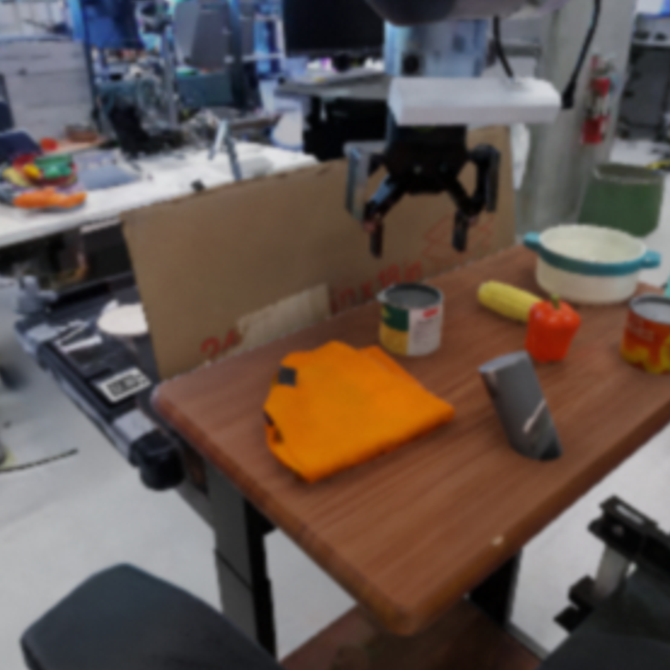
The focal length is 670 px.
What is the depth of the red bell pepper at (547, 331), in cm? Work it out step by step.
Actual span ≈ 6.2 cm
Edge pixels: (535, 359), (561, 302)
Apparent span = √((561 - 535)² + (359 - 302)²) = 63 px
Depth = focal length × actual span / apparent span = 670 × 6.2 / 63 = 65.9 cm
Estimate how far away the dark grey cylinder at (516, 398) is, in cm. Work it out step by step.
Actual span ≈ 9.1 cm
Edge pixels: (501, 356), (540, 461)
Apparent span = √((540 - 501)² + (461 - 356)²) = 112 px
Depth = focal length × actual span / apparent span = 670 × 9.1 / 112 = 54.4 cm
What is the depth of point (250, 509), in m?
0.643
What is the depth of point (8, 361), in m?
2.218
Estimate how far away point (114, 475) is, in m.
1.691
